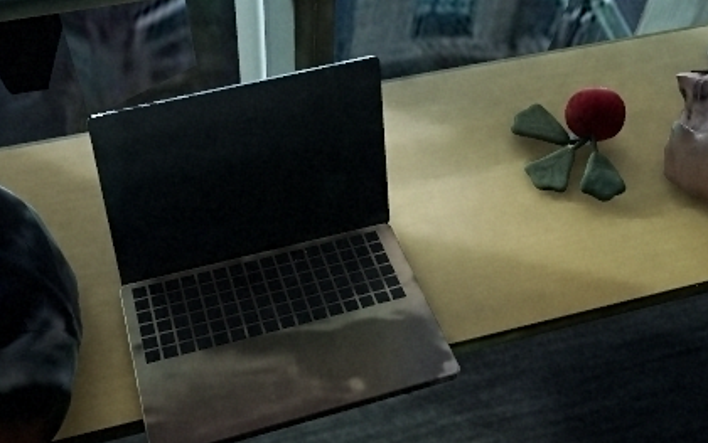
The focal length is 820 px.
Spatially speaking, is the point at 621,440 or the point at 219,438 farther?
the point at 621,440

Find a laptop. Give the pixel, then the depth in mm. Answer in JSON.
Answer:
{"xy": [213, 283], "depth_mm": 945}

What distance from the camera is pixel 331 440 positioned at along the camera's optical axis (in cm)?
164.6

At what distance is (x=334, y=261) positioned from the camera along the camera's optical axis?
975 mm

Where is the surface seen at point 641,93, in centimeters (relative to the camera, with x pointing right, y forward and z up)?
(42.3, 122.5, 18.9)

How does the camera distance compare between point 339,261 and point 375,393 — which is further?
point 339,261

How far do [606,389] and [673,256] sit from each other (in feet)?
2.645

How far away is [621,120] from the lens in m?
1.098

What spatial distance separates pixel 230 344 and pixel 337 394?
5.20 inches

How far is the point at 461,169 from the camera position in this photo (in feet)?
3.627

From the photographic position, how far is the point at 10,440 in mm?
755

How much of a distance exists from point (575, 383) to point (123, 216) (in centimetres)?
116.8

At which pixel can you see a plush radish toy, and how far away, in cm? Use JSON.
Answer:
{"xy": [589, 113], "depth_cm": 109.0}

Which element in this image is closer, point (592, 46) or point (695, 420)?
point (592, 46)

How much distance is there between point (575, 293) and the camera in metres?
0.980

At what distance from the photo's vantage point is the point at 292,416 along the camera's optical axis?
84.3cm

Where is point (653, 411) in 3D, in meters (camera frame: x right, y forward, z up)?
(0.617, 1.727, -0.393)

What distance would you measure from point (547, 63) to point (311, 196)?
0.494m

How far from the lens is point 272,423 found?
32.94 inches
